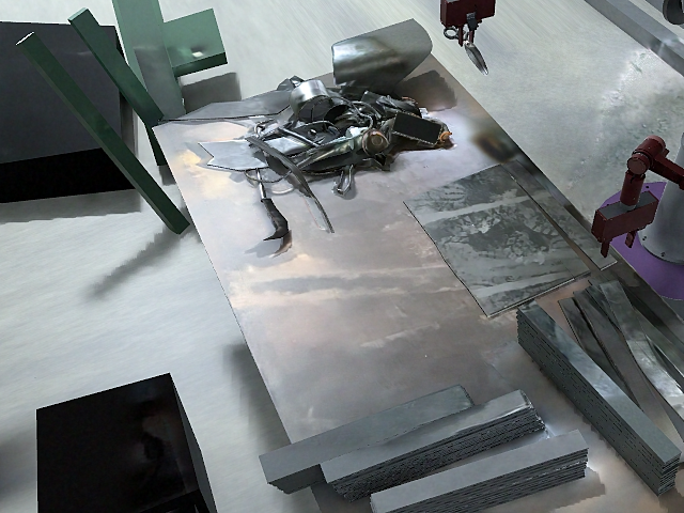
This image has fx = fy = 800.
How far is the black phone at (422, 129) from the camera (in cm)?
255.3
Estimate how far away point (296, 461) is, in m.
1.747
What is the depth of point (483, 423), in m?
1.777
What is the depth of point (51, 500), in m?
2.047
